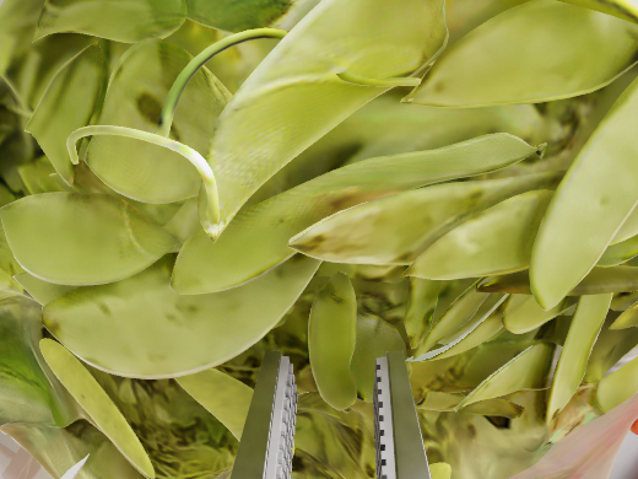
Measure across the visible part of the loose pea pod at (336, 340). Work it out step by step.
True size ≈ 1.4 cm
Opposite edges: (308, 340), (355, 340)
Size in the image = 355 − 308 = 47 px
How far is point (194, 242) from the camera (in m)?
0.073
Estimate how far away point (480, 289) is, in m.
0.093
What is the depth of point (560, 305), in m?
0.128
